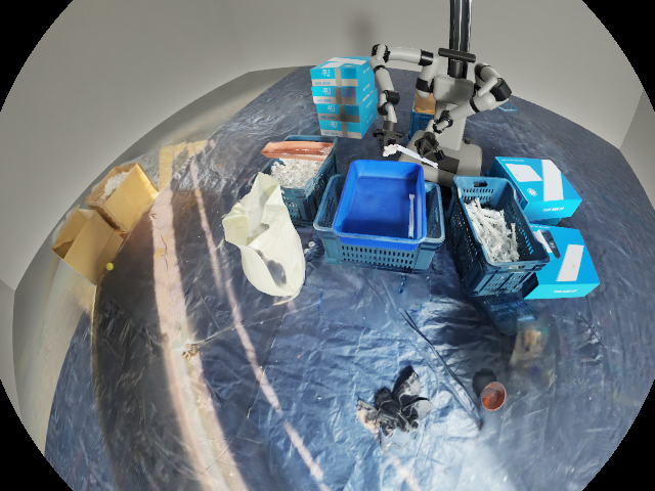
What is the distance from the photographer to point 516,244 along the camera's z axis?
0.912m

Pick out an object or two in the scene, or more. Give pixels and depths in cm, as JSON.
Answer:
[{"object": "blue carton", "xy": [536, 188], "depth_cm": 87.7}, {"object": "blue tray", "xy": [377, 224], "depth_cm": 92.7}, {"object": "pale yellow sack", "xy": [264, 240], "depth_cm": 84.2}, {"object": "black cloth", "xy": [404, 393], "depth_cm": 72.4}, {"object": "stacked blue cartons", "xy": [357, 113], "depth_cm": 158.0}, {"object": "orange-brown container", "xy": [313, 148], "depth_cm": 130.8}]

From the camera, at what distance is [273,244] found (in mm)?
874

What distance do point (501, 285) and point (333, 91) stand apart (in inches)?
63.19

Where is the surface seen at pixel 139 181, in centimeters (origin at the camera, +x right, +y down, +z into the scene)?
(-156.1, -53.2, 155.8)

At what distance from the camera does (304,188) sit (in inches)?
42.46

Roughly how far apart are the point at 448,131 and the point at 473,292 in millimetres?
816

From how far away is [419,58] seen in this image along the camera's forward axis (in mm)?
852

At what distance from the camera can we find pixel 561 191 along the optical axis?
2.758ft

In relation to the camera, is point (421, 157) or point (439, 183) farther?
point (439, 183)

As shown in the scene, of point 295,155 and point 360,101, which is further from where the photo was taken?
point 360,101

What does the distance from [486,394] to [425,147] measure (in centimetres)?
103.4

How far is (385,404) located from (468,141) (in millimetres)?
1497

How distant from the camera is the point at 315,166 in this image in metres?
1.260

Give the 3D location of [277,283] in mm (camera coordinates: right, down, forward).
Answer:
(-203, 157, 973)

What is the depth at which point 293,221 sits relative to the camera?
4.340 feet

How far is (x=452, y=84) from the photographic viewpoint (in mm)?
846

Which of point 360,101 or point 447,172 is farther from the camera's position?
point 360,101
